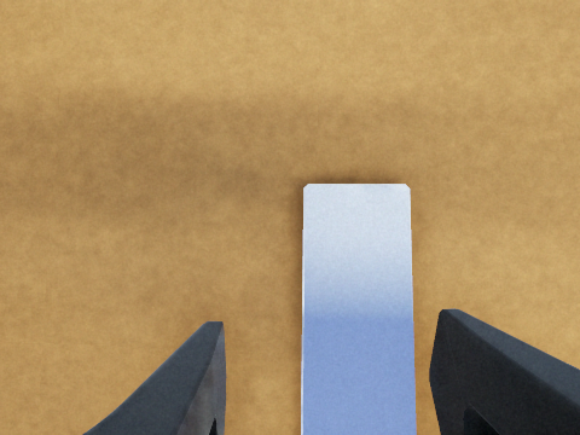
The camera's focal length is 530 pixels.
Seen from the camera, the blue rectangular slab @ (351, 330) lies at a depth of 10.9 cm.
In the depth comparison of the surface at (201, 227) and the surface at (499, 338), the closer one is the surface at (499, 338).
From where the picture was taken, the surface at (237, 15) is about 11.8 cm away.
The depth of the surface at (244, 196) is 11.4 cm.
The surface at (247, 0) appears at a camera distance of 11.8 cm.
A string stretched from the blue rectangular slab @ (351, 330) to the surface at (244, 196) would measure 3.6 cm.
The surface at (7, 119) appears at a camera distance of 11.7 cm.
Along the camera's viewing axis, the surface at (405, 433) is 10.7 cm out.
